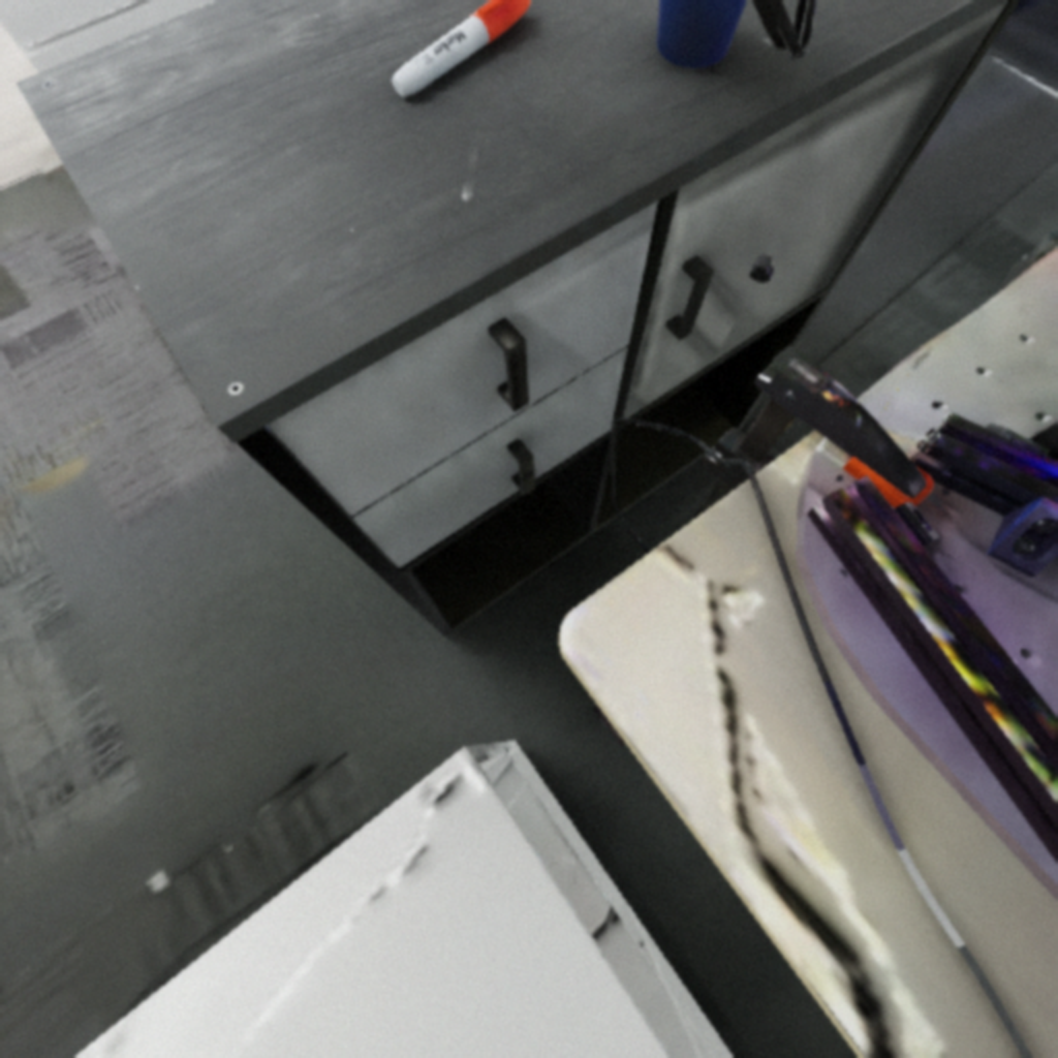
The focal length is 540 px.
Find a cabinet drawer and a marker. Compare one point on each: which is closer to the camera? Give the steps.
Cabinet drawer: at (569, 321), depth ≈ 45.1 cm
Marker: at (451, 46), depth ≈ 40.7 cm
Comparison: 40.7 < 45.1
Closer: marker
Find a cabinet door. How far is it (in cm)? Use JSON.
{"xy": [806, 189], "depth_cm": 51.6}
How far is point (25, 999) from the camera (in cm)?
84.4
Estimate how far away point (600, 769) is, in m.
0.936
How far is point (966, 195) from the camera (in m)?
1.389
